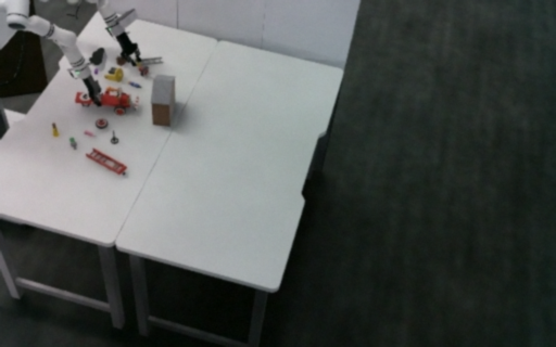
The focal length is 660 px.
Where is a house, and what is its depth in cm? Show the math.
Pixel: (162, 103)
Opposite edges: (163, 75), (163, 125)
Apparent span = 125 - 75 = 50 px
Actual span ≈ 20.2 cm
Distance = focal length × actual span / apparent span = 660 × 20.2 / 50 = 266.6 cm
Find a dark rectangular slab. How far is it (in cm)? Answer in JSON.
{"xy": [33, 52], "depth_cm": 395.7}
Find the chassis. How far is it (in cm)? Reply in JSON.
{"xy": [121, 98], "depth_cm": 267.6}
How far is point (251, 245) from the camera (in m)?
2.361
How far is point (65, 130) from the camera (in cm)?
262.6
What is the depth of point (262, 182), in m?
2.550
